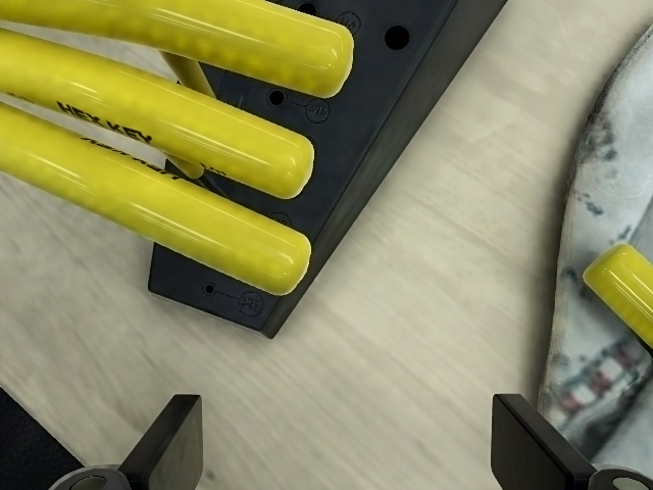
Operator: Where along the depth axis is point <378, 287>, counting from the camera?
A: 73.5 cm
B: 47.4 cm
C: 30.5 cm
D: 19.7 cm
Robot: D
Operator: is point <274, 480> further away than 8 cm from cam
A: No
B: Yes
Robot: B
Operator: Can you tell how far point <434, 423> is from the camera?
A: 18.3 cm
B: 9.8 cm
Robot: A
Operator: Give me the range from the camera to point <409, 364>.
A: 28.3 cm
B: 18.9 cm
Robot: B
